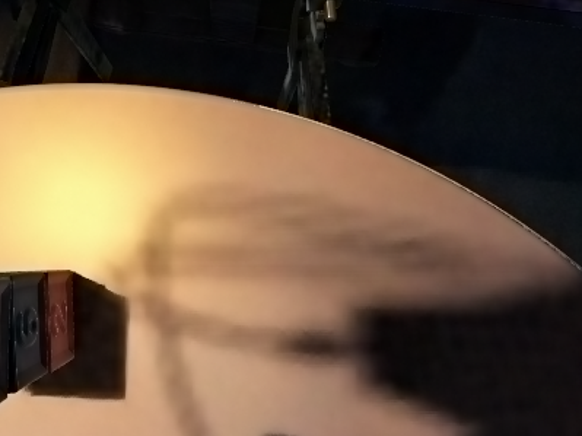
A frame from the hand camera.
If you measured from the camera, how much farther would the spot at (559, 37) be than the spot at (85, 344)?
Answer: About 1167 millimetres
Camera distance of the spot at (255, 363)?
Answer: About 398 millimetres
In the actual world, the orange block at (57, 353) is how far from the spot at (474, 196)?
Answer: About 253 millimetres
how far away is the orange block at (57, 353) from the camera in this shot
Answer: About 354 millimetres
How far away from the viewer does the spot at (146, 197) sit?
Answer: About 396 millimetres
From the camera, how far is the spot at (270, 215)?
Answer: About 403 millimetres
